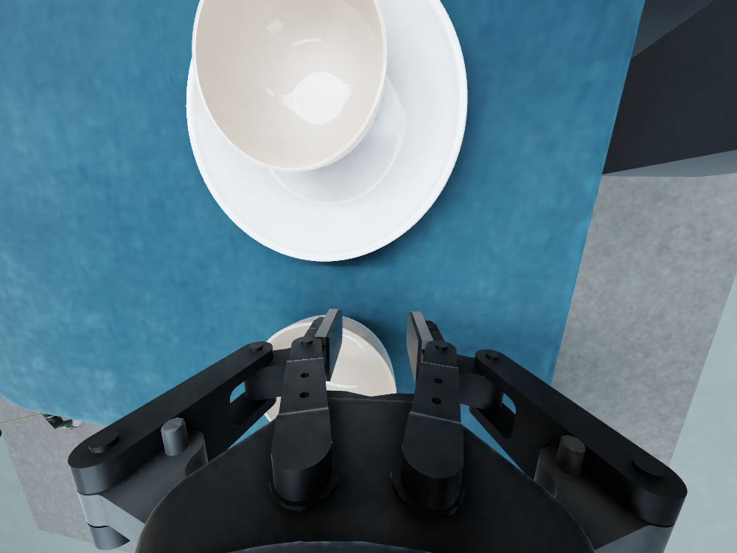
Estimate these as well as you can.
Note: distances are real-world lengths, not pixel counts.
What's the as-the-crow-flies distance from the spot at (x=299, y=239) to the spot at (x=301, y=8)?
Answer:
roughly 6.0 inches
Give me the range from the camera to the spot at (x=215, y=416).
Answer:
roughly 3.3 inches
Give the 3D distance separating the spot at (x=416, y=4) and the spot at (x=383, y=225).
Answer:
roughly 5.5 inches
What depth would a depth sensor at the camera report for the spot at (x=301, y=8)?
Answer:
roughly 7.1 inches
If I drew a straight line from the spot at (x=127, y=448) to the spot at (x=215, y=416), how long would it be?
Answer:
roughly 0.9 inches
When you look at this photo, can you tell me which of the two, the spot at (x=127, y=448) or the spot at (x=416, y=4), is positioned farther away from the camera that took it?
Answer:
the spot at (x=416, y=4)
